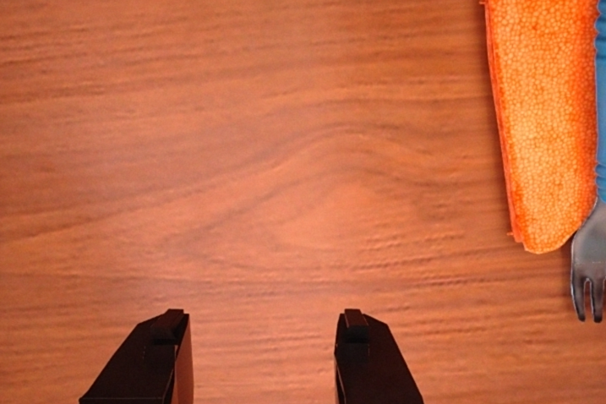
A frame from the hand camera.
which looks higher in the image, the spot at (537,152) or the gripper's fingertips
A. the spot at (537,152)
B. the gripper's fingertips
A
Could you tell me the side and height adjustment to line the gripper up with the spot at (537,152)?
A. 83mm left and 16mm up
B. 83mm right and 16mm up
B
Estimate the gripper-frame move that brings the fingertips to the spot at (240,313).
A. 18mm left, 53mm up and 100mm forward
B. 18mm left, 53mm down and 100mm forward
B
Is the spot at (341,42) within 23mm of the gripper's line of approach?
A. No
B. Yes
A
